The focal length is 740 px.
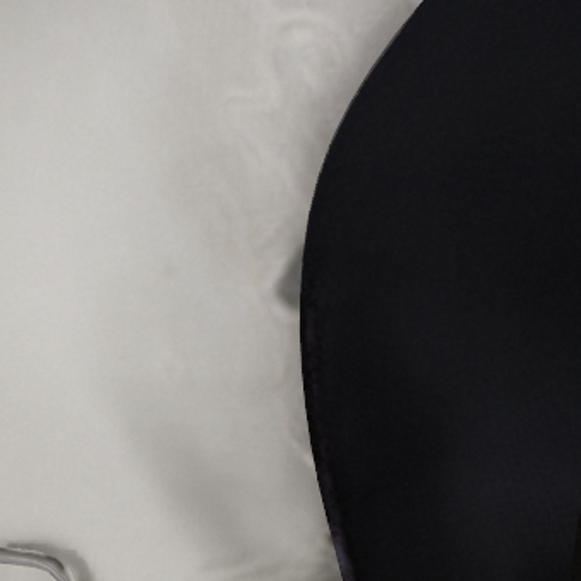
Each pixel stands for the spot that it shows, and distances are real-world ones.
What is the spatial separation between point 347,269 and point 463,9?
43 millimetres

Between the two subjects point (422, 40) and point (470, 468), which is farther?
point (470, 468)

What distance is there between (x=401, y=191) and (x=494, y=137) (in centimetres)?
1.6

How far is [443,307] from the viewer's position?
0.413 ft

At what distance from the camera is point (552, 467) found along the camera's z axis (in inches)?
5.36

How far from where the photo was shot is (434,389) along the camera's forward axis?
0.132 meters

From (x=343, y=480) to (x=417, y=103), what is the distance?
0.069m

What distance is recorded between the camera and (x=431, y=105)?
10.9 cm

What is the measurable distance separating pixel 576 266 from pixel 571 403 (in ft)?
0.085

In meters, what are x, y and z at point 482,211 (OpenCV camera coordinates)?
(0.030, -0.012, 0.118)

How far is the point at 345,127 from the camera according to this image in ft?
0.362

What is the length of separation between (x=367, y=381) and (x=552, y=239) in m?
0.039

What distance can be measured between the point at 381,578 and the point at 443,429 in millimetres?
33

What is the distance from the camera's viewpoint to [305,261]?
0.120m

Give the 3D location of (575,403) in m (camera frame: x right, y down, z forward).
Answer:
(0.050, 0.020, 0.133)

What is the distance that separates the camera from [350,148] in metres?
0.112

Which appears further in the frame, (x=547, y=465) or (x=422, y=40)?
(x=547, y=465)

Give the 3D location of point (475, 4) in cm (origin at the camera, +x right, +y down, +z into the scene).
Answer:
(2.5, -3.9, 10.2)

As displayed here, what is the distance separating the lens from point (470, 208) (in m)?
0.118

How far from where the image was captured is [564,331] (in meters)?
0.129

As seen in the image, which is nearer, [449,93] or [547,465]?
[449,93]
